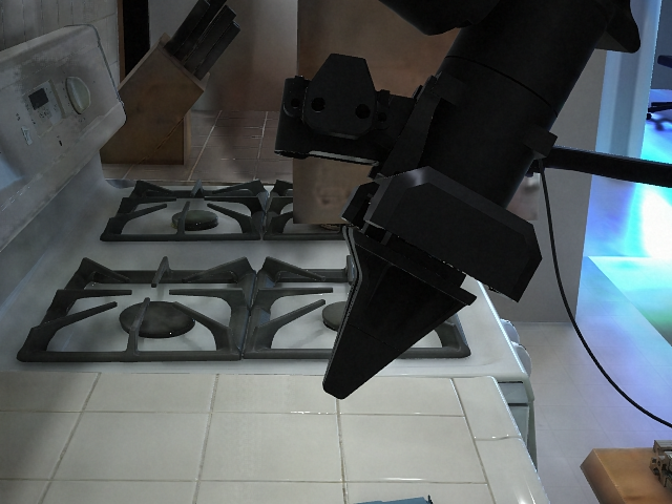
Report the depth value at the knife at (172, 41). Use m. Digits only.
1.701
How far back from the lens is the spot at (416, 389)? Use m. Digits only.
0.901
Give me the depth of the stove burner grate at (261, 300). Use m. Digits only.
1.084
